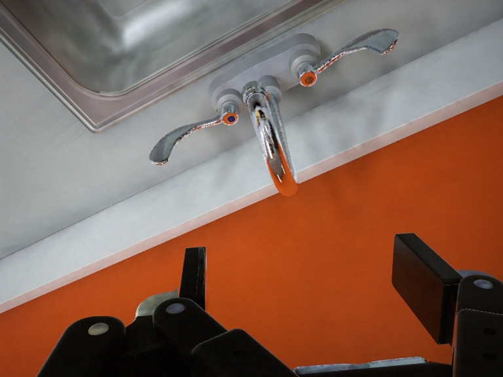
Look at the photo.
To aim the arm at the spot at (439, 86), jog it 23.8 cm right and 3.2 cm up.
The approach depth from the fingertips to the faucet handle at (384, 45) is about 31.6 cm.
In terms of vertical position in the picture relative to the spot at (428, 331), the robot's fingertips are further up.
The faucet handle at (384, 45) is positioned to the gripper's right.
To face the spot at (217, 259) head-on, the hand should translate 2.9 cm left and 17.4 cm down.
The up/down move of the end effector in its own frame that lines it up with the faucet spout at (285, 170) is 2.2 cm down.
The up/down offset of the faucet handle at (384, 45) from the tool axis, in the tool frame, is 7.7 cm up.
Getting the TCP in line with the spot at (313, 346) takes 5.9 cm right and 19.6 cm down.
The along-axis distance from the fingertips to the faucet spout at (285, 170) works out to 20.9 cm.
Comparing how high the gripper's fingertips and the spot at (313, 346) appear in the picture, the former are higher.
